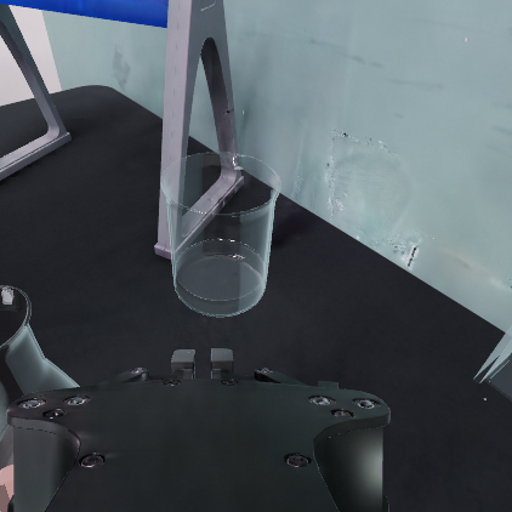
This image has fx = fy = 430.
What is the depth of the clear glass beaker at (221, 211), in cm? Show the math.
True size ≈ 14.3 cm
Edge pixels: (221, 151), (221, 316)
Apparent size = 316 - 151 = 165 px
Distance from the camera = focal length · true size / apparent size = 430 · 14.3 / 165 = 37.3 cm
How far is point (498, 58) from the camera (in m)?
0.29
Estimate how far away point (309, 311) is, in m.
0.39
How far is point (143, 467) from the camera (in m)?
0.07
